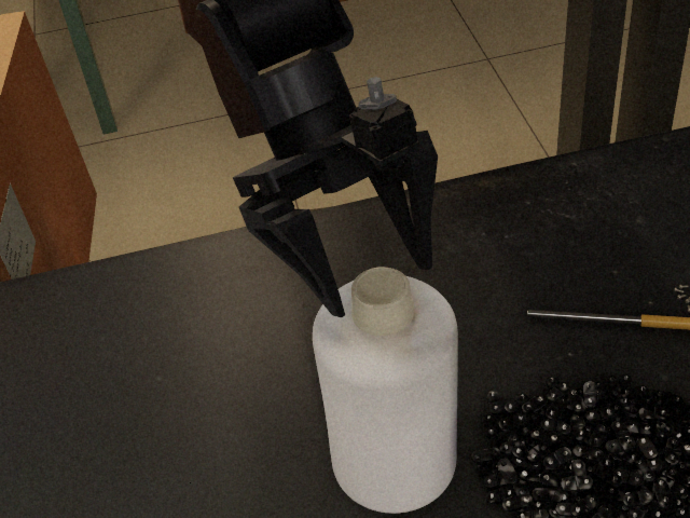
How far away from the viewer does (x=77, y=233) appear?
1301 millimetres

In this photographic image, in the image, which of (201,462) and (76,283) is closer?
(201,462)

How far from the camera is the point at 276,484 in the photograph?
2.456 ft

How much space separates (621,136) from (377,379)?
98.3cm

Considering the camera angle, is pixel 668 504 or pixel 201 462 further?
pixel 201 462

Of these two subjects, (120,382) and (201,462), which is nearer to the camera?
(201,462)

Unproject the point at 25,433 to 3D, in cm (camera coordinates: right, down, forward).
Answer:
(-26.1, 14.2, 80.5)

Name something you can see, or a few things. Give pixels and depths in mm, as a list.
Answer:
- white plastic bottle (388, 420): 637 mm
- yellow rod (676, 325): 811 mm

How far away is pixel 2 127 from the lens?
3.431 feet

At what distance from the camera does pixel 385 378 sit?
0.610 meters

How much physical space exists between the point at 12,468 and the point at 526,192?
0.526 meters

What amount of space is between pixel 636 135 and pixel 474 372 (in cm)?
74.2

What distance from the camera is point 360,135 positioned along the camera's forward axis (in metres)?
0.509

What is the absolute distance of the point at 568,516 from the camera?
0.698 meters

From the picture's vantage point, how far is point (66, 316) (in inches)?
35.19

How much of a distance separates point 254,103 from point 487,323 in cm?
36.8

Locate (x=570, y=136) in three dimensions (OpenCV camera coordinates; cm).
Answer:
(32.4, -17.6, 141.6)

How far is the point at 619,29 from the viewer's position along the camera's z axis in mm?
1268
